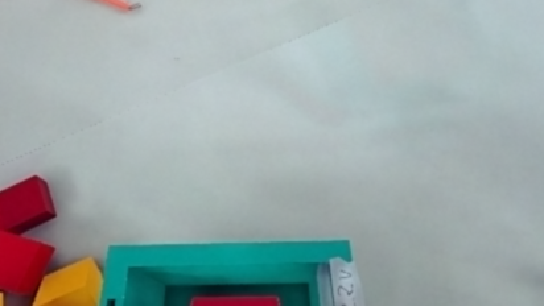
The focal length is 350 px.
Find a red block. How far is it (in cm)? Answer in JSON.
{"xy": [25, 206], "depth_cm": 25.1}
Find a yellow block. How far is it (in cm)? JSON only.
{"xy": [82, 282], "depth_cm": 21.4}
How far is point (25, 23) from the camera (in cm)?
35.9
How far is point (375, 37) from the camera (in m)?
0.341
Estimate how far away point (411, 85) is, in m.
0.314
